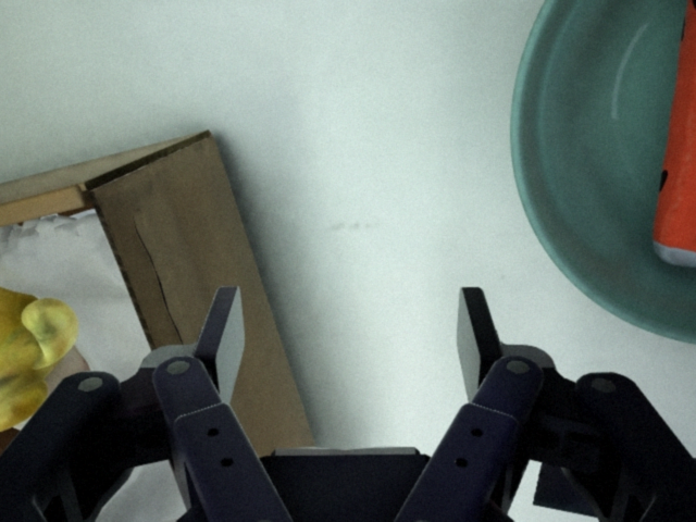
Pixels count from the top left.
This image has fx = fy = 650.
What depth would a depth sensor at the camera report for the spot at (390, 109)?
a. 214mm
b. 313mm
b. 313mm
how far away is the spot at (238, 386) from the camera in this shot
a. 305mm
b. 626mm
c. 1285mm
a. 305mm
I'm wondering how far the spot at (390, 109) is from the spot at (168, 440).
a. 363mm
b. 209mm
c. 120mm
b. 209mm
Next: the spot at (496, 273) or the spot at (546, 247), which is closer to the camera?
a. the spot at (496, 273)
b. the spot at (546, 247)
b. the spot at (546, 247)
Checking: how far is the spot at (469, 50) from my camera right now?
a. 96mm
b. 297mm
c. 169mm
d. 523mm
b. 297mm
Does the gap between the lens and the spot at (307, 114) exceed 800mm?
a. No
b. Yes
a. No
